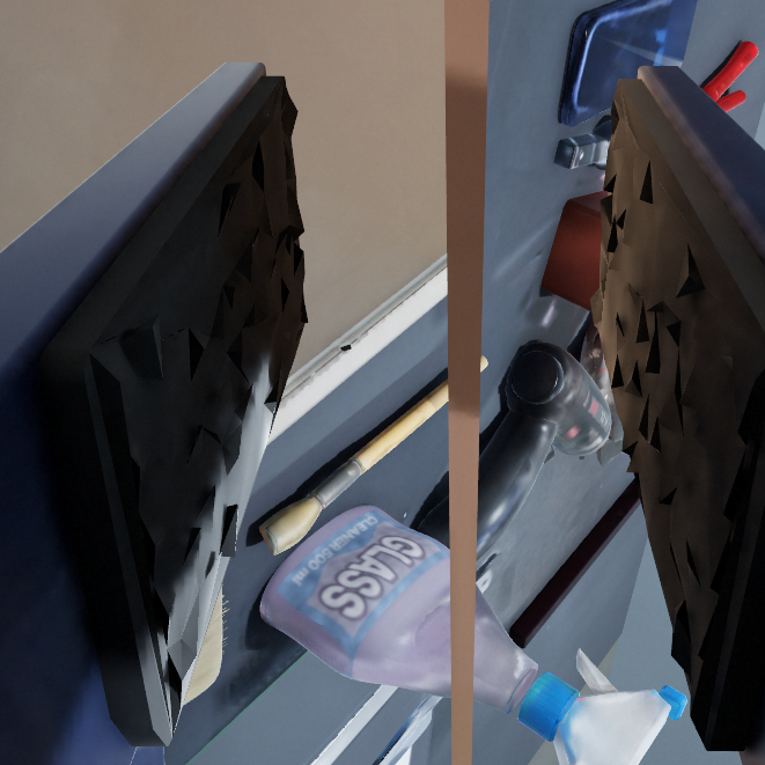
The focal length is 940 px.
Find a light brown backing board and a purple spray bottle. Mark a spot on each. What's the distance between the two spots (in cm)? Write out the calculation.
Light brown backing board: pixel (464, 23), depth ≈ 5.3 cm
Purple spray bottle: pixel (359, 568), depth ≈ 50.6 cm
Gap in the image plane ≈ 16.1 cm
Depth gap = 50.6 - 5.3 = 45.3 cm
Total distance = √(gap in the image plane² + depth gap²) = √(16.1² + 45.3²) = 48.1 cm
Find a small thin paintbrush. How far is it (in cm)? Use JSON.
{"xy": [286, 535], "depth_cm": 46.7}
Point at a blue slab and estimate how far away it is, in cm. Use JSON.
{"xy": [668, 13], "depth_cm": 59.7}
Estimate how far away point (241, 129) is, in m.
0.07
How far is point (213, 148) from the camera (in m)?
0.07
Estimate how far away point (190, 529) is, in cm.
5.5
